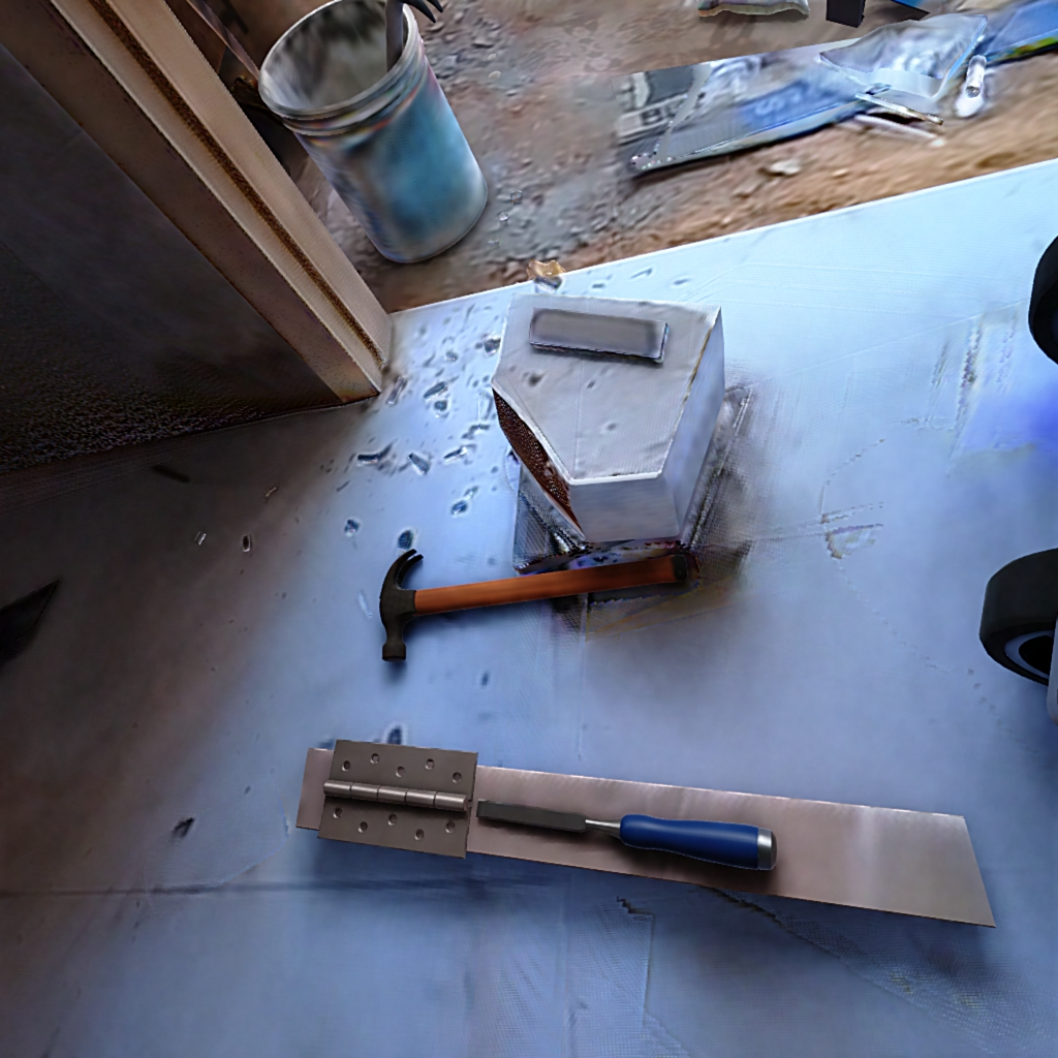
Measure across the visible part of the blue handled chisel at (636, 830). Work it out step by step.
Real size ~ 21.5 cm
Opposite edges: (477, 808), (777, 850)
Size in pixels = sqrt((777 - 477)**2 + (850 - 808)**2) = 303 px
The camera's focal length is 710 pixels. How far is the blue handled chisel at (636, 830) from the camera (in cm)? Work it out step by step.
Distance = focal length * real size / size in pixels = 710 * 21.5 / 303 = 50.4 cm
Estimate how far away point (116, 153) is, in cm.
50.5
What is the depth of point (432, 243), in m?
0.890
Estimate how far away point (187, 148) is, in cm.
52.0
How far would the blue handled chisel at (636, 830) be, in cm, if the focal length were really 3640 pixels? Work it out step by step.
Distance = focal length * real size / size in pixels = 3640 * 21.5 / 303 = 258.3 cm
